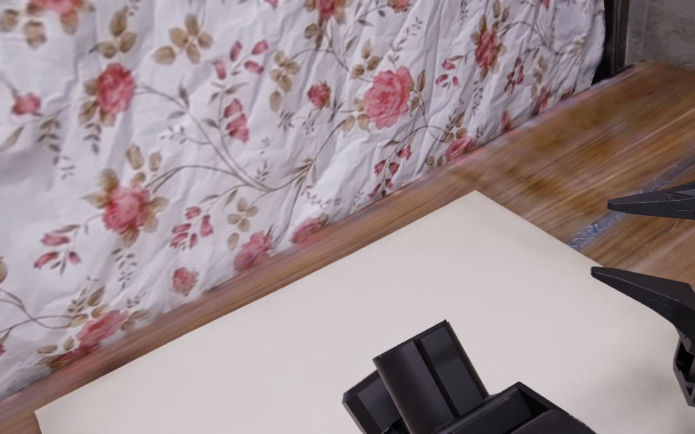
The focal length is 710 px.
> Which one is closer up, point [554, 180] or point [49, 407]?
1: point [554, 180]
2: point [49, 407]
2
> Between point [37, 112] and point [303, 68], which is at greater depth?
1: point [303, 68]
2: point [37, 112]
1
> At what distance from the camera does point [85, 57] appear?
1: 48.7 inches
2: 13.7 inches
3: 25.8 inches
3
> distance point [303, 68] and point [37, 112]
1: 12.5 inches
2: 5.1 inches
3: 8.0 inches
1
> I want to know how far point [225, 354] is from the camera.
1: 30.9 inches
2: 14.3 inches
1
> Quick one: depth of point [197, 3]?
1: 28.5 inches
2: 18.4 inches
1
